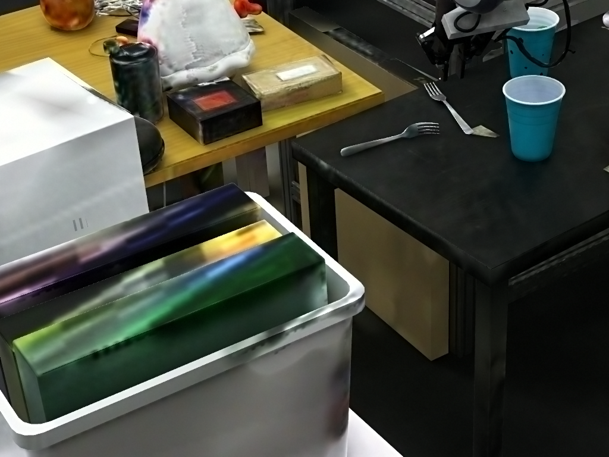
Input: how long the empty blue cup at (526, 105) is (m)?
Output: ~0.14m
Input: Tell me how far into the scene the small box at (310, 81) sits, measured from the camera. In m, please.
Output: ~2.22m
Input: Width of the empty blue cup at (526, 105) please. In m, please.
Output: ~0.08m
